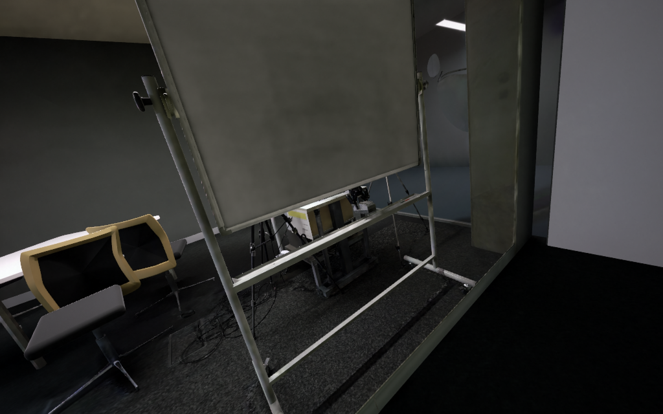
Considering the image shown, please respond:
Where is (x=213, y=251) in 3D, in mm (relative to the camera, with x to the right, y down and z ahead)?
(-397, 152, 753)

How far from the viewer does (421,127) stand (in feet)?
4.41

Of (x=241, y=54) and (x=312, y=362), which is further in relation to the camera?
(x=312, y=362)

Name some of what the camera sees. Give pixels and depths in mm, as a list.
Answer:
- whiteboard [276, 97]: 821 mm
- chair [147, 243]: 1779 mm

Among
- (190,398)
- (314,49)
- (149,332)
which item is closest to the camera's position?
(314,49)

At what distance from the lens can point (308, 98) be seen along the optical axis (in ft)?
2.94

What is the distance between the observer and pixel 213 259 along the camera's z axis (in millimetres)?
761

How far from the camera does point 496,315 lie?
4.147 feet

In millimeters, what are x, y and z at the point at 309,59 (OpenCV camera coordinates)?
(-85, -579, 872)

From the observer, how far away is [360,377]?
108.7 cm

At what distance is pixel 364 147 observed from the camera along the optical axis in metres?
1.11

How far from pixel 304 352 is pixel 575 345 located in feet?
4.13

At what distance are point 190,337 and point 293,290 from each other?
0.78m

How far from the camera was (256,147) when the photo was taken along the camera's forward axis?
0.81 meters

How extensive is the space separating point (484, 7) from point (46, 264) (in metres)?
3.12

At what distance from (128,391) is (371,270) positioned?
1.71 m

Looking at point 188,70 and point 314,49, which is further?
point 314,49

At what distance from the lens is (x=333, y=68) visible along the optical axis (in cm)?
93.9
